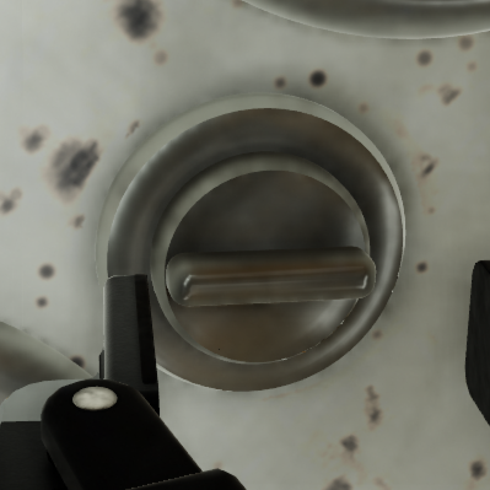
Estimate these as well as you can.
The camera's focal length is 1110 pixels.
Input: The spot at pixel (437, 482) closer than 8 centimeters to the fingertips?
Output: yes
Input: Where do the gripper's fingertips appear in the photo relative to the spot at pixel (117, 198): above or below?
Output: below
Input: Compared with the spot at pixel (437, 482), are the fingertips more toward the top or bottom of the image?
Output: top
